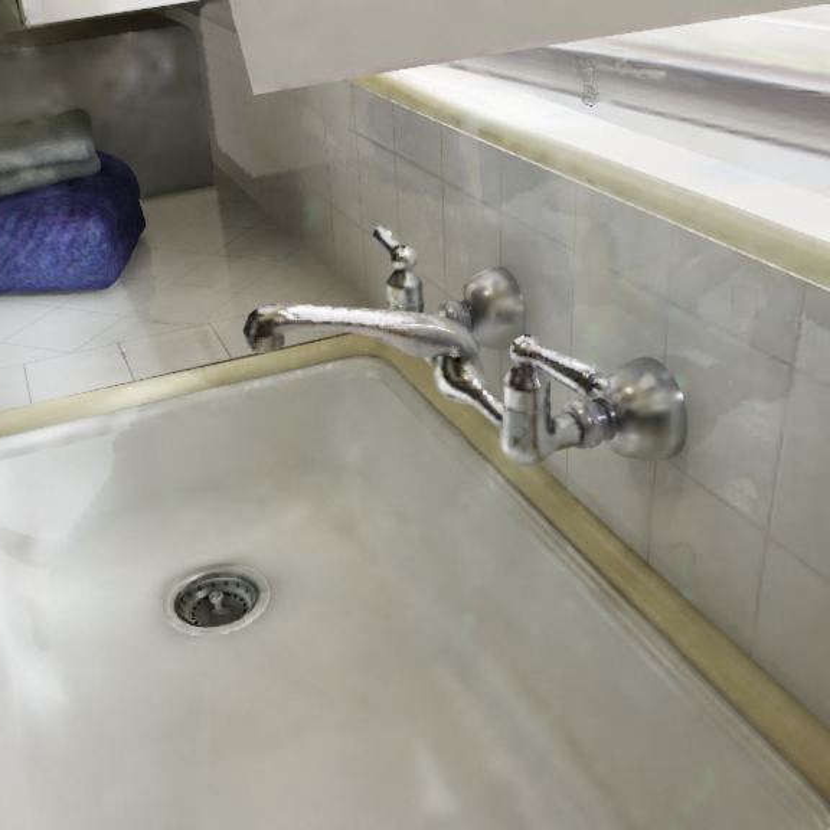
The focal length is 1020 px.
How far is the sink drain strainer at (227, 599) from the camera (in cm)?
103.3
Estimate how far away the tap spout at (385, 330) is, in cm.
72.9
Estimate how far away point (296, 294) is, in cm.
124.7
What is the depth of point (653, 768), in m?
0.681
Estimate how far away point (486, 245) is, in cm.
86.1
